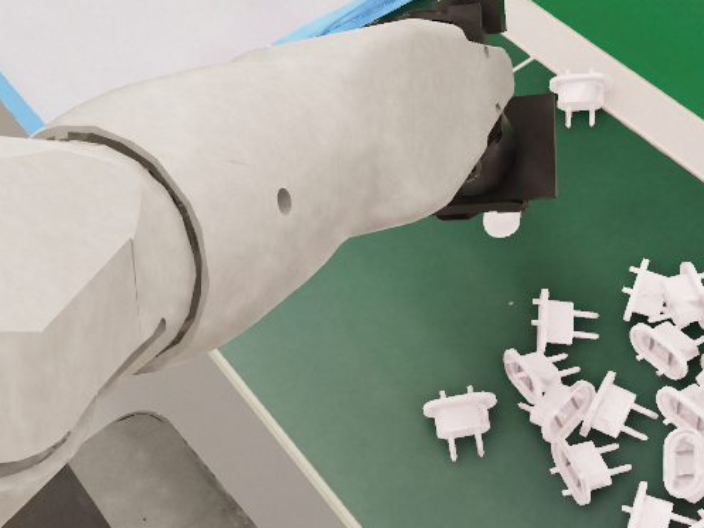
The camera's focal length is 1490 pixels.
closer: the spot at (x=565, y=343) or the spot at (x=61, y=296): The spot at (x=61, y=296)
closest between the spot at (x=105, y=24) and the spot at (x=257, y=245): The spot at (x=257, y=245)
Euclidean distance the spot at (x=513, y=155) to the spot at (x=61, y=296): 20.6 in
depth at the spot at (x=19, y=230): 16.4 in
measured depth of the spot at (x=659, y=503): 35.0 in
